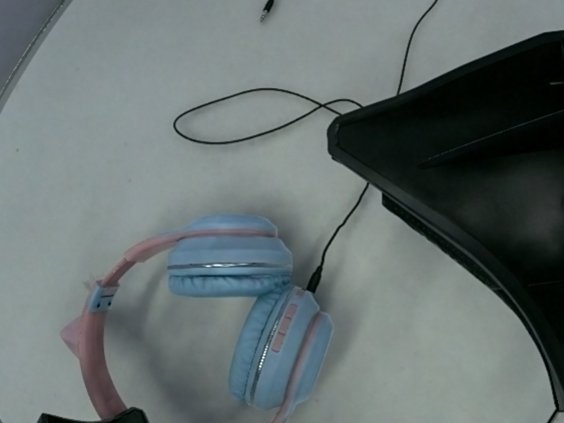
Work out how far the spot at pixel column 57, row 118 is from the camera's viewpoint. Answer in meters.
0.429
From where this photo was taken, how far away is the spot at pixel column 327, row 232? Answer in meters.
0.352
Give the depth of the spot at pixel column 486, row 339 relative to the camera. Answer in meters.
0.312
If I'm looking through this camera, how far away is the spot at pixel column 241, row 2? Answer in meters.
0.406
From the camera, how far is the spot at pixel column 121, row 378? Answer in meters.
0.368
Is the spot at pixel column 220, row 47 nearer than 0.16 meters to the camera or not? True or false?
false
